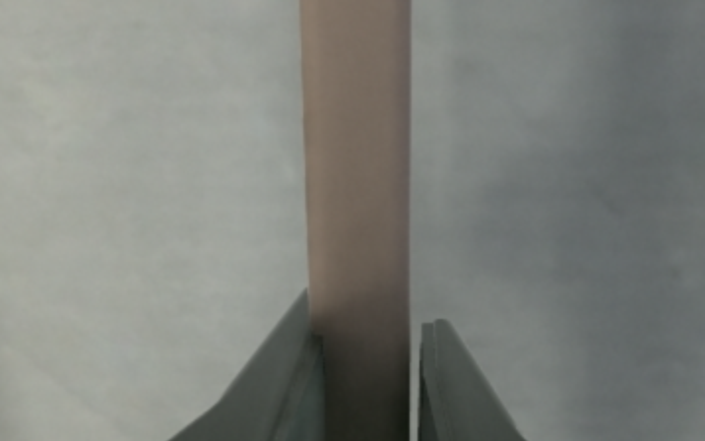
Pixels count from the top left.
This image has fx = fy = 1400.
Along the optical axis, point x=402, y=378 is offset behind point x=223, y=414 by 2.4 cm.
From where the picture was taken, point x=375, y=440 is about 13.2 cm away.
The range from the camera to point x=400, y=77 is 11.6 cm.
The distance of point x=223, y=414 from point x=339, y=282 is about 2.3 cm.
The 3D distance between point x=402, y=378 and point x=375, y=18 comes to 3.5 cm.
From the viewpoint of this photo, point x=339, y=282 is 12.4 cm away.
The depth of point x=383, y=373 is 12.9 cm.
